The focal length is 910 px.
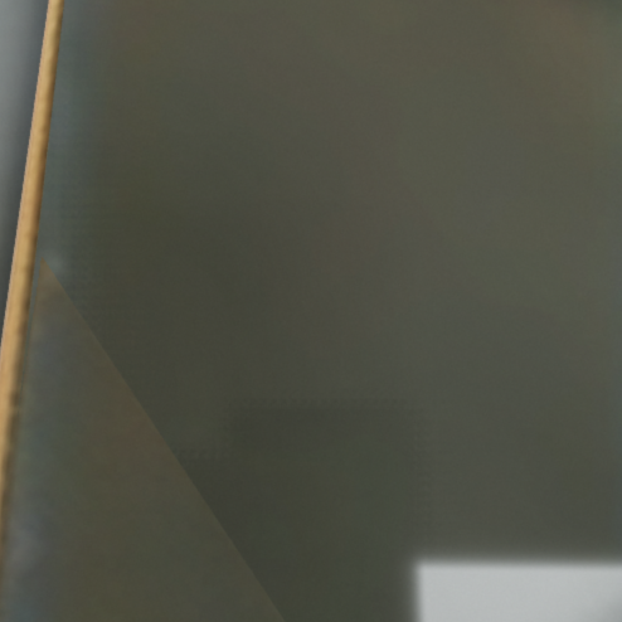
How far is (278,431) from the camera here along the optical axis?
0.094 m

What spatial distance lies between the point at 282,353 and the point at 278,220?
0.57 inches

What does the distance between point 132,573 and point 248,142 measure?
47 millimetres

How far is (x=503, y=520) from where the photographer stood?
9.3cm

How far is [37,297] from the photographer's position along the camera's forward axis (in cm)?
9.6

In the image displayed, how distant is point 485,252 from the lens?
9.9cm

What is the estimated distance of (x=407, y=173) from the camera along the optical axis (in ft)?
0.329

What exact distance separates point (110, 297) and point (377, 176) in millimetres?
32

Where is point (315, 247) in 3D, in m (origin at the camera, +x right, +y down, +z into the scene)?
(0.000, -0.007, 0.098)

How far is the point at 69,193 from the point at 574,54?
59mm

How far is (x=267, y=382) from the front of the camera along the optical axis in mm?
95

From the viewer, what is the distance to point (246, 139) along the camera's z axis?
0.329 feet

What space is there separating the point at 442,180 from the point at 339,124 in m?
0.013

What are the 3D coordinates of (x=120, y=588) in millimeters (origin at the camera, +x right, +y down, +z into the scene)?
(-19, 28, 90)

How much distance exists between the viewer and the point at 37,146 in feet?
0.333

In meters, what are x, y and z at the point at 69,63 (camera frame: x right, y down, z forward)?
(-0.027, -0.028, 0.102)

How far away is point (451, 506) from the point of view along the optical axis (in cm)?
9.3
